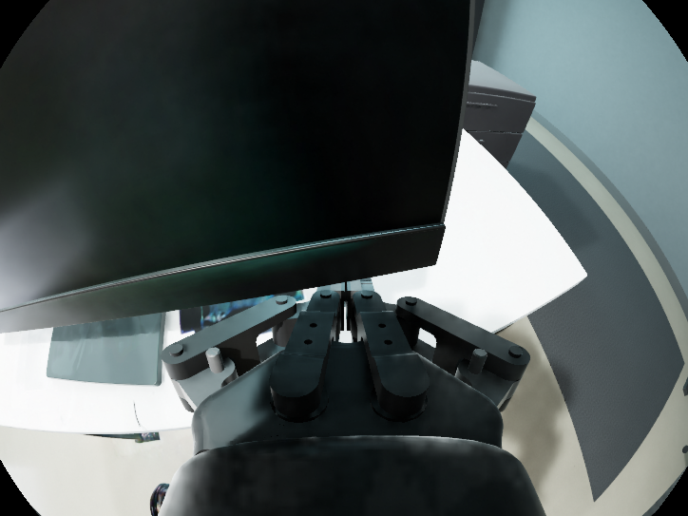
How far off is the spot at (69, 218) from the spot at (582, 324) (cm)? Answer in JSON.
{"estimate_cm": 168}
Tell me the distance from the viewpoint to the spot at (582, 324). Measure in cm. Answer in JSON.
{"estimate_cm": 101}
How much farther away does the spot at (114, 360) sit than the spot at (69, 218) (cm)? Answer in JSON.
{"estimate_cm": 15}
